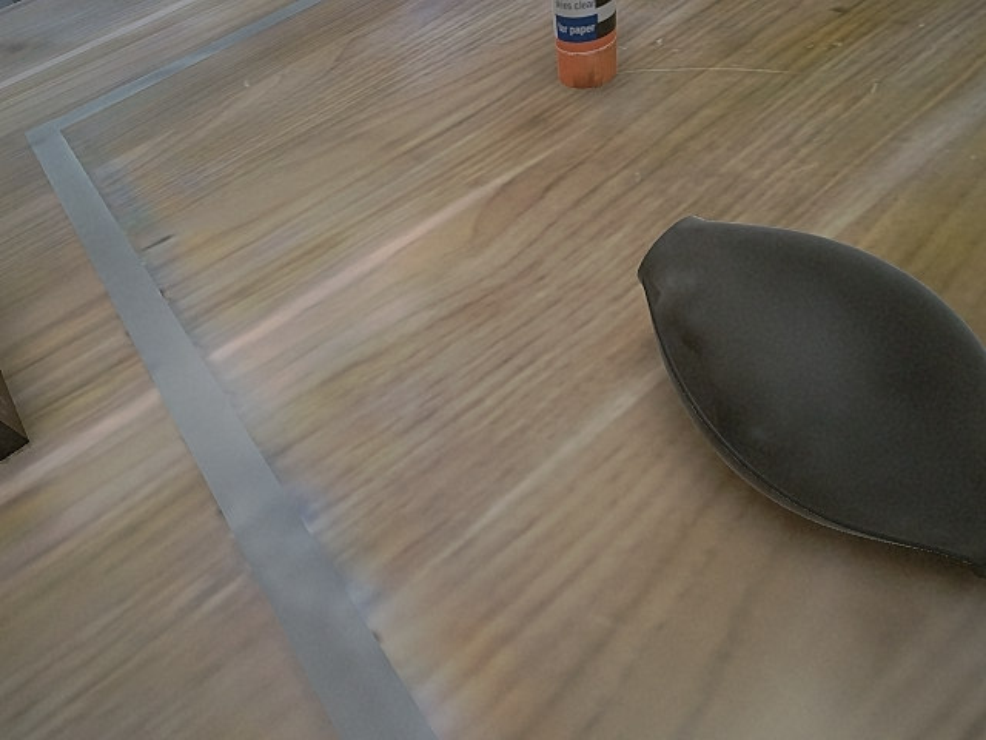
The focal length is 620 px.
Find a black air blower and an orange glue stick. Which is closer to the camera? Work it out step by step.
Black air blower: pixel (804, 363), depth ≈ 11.0 cm
Orange glue stick: pixel (580, 59), depth ≈ 26.1 cm
Depths: 11.0 < 26.1
Closer: black air blower
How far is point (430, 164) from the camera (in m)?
0.257
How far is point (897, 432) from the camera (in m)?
0.105
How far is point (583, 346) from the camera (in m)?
0.184
